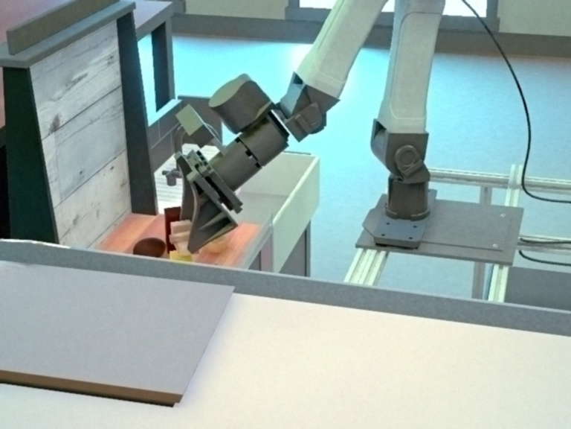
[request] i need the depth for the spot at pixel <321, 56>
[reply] Around 1.34 m
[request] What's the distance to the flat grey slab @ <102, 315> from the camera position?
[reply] Around 1.04 m
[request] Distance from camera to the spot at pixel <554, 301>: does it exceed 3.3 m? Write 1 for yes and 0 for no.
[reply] 0
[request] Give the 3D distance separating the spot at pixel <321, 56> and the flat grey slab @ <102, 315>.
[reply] Around 0.50 m
